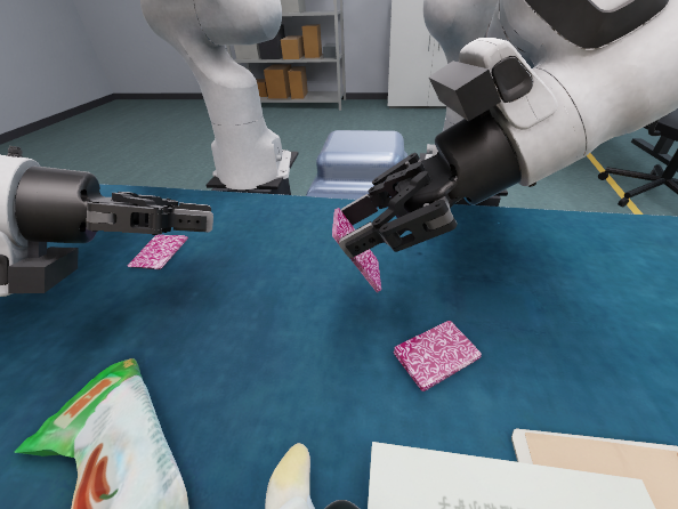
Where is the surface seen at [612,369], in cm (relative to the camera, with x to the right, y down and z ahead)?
(31.4, 13.0, 36.8)

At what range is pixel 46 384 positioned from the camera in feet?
1.31

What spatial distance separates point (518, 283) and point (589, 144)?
0.28m

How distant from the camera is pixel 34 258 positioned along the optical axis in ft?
1.09

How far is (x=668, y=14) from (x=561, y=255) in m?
0.38

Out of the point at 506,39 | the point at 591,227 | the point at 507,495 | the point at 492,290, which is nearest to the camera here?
the point at 507,495

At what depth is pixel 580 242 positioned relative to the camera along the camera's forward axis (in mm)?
539

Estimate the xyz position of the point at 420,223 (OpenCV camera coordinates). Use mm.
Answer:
(67, -26, 259)

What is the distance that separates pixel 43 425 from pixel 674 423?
24.76 inches

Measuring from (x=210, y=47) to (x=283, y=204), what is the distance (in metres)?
0.32

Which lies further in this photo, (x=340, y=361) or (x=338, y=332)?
(x=338, y=332)

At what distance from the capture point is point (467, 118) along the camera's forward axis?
0.753ft

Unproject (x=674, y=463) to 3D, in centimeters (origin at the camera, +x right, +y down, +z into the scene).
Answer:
(30.3, 18.8, 29.3)

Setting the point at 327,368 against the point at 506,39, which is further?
the point at 327,368

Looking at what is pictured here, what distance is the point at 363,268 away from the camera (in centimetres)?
33.3

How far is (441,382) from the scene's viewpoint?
369mm

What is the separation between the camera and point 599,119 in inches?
9.04

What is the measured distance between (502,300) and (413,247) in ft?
0.53

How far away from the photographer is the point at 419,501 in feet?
0.80

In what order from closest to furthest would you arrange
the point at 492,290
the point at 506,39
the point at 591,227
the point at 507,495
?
the point at 507,495 → the point at 506,39 → the point at 492,290 → the point at 591,227

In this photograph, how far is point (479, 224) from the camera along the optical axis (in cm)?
59.4

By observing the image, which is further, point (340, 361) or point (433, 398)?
point (340, 361)

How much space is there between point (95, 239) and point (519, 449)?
0.72m
